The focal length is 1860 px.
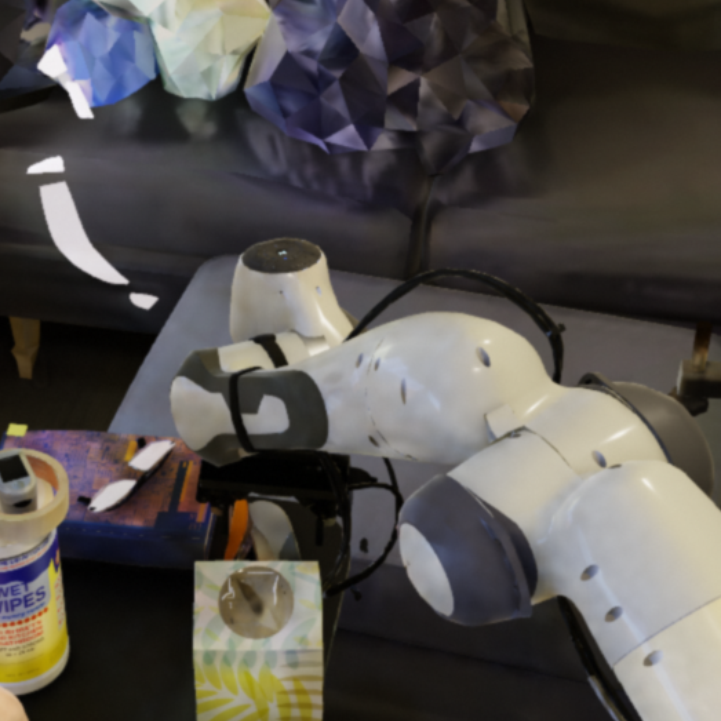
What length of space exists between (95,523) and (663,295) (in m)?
1.31

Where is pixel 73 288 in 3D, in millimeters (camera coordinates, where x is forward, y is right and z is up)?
(3076, -476, 120)

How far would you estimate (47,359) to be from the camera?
3297 mm

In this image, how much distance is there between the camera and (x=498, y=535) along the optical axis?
117.8 cm

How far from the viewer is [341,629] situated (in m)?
2.41

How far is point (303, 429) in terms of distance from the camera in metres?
1.40

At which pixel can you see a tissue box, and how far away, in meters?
(236,678), 1.630 meters

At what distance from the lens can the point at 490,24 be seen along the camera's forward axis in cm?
305.4

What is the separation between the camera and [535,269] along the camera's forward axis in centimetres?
291.2

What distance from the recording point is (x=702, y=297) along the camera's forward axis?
289.1cm

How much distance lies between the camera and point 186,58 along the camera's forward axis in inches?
119.83

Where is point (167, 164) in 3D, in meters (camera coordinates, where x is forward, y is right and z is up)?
(2.929, -0.303, 0.307)
